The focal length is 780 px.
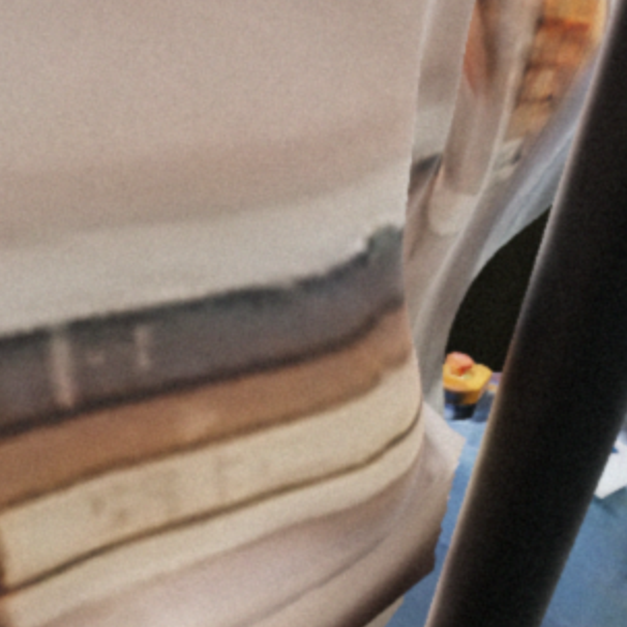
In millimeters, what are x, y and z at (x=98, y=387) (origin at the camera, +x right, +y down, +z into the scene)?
(-47, 16, 167)

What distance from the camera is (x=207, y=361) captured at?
0.593ft

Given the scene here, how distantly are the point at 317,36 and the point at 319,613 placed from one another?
6.83 inches

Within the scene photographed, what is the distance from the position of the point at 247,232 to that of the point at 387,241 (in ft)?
0.158

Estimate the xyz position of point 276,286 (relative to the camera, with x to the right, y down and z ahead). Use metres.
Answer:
(-0.009, -0.006, 0.185)

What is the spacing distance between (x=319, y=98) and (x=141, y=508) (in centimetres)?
10.4

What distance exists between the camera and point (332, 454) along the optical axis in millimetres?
214

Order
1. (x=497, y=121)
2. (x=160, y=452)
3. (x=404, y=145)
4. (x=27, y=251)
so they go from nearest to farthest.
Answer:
(x=27, y=251)
(x=160, y=452)
(x=404, y=145)
(x=497, y=121)

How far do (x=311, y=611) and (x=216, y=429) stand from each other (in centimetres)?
8.7

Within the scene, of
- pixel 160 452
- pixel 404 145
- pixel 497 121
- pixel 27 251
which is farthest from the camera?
pixel 497 121

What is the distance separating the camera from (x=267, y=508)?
0.207m

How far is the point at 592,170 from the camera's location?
126 millimetres

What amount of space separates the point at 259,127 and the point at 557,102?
277 mm

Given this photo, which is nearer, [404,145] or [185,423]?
[185,423]

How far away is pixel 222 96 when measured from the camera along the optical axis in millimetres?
164

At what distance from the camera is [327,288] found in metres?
0.195

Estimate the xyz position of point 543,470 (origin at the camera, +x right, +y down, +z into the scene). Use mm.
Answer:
(43, 29, 143)

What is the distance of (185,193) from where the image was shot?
0.535 ft

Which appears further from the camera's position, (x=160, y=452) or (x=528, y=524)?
(x=160, y=452)

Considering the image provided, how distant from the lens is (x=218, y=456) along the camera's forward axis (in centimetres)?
19.0

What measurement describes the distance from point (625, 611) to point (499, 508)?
120.7 centimetres

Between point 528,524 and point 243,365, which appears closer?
point 528,524

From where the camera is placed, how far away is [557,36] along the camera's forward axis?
1.195 feet
